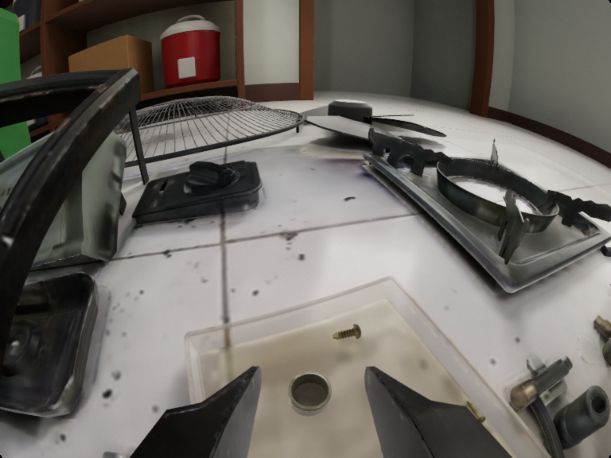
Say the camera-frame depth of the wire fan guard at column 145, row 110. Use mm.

383mm

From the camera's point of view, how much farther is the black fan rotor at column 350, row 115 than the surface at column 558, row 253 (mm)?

308mm

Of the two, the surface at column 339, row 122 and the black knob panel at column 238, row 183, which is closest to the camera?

The black knob panel at column 238, row 183

